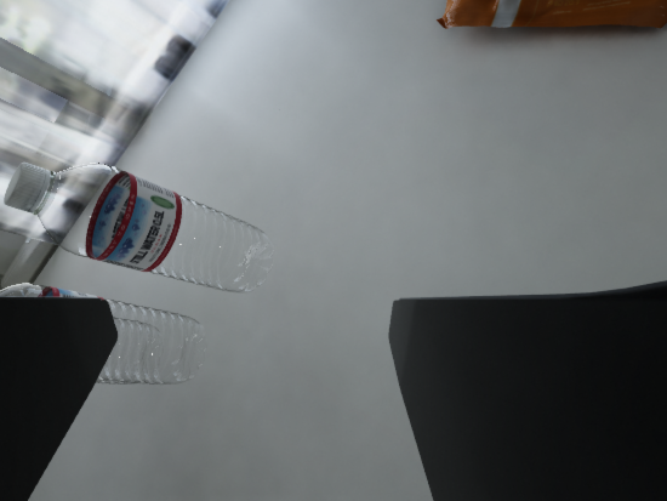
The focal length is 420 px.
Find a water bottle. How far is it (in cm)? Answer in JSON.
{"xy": [108, 218], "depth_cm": 26.0}
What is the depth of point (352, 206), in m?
0.326
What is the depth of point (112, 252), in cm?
27.3
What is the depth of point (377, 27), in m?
0.380
